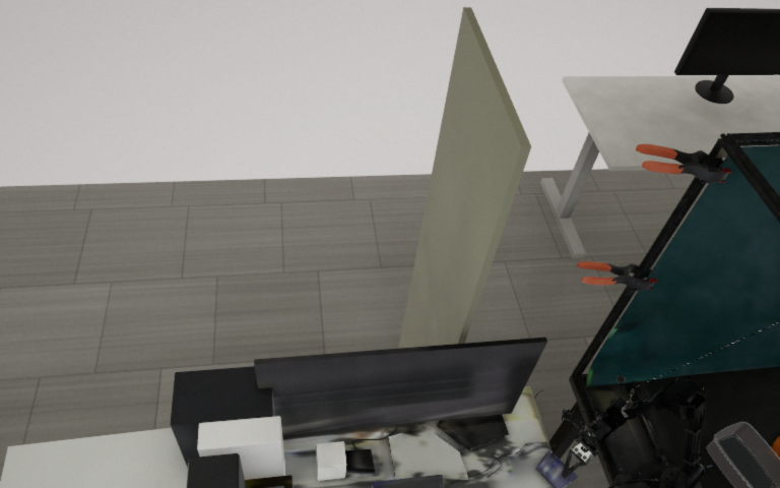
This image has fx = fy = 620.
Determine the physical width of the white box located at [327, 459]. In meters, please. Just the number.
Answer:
0.08
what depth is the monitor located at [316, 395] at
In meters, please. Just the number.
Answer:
1.69
